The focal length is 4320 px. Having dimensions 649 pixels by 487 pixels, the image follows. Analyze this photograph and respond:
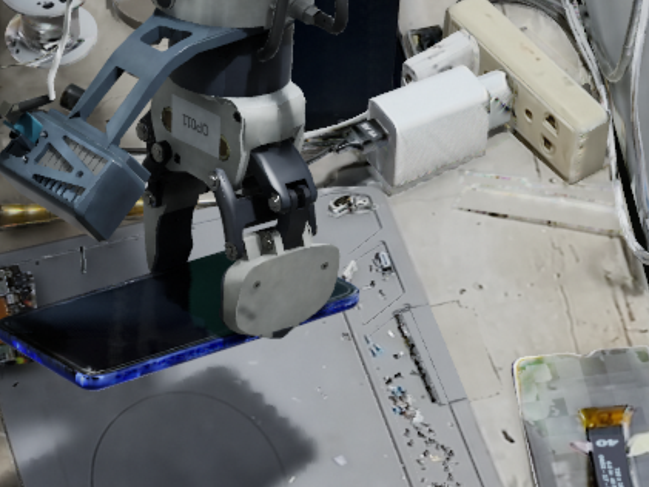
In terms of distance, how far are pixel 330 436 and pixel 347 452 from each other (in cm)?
1.3

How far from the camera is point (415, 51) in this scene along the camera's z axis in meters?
2.303

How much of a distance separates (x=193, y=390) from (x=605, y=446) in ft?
0.683

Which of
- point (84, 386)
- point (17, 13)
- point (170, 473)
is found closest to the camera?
point (84, 386)

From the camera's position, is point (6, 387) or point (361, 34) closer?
point (6, 387)

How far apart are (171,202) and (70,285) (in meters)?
0.187

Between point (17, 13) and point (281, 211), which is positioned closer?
point (281, 211)

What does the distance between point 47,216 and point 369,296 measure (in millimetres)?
175

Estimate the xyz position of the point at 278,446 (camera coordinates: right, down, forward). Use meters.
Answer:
(-0.023, 0.100, 2.126)

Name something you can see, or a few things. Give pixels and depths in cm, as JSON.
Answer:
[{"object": "blue smartphone", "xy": [85, 333], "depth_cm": 198.2}, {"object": "white charger", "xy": [426, 111], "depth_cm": 221.2}, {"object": "grey phone screen", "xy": [625, 469], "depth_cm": 210.1}]

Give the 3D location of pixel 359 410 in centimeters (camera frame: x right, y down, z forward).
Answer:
(1.8, 8.3, 214.0)

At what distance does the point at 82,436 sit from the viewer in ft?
7.002

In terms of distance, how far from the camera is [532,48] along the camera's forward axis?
7.385 ft

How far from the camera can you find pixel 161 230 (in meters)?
2.040

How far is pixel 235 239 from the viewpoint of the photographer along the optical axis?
1.968m

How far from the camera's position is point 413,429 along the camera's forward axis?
2.131 m

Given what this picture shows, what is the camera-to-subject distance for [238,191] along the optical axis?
1976mm

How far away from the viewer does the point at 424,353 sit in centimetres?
216.4
